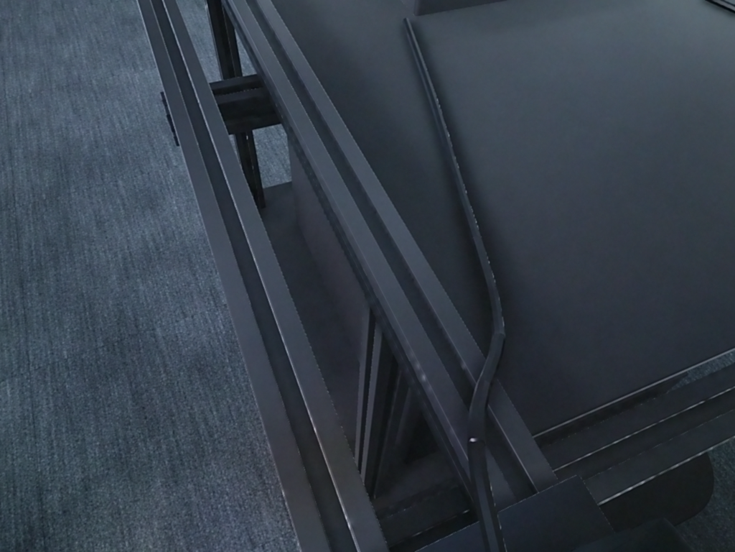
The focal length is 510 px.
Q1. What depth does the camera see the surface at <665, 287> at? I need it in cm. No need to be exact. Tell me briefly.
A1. The camera is 29 cm from the surface at <665, 287>.

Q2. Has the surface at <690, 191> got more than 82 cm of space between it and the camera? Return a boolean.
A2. false

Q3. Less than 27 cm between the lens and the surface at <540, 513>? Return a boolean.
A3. true

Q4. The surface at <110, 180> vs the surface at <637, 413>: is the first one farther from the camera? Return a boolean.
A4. true

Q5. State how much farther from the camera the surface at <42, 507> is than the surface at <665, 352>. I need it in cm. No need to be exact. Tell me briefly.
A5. It's 63 cm farther away.

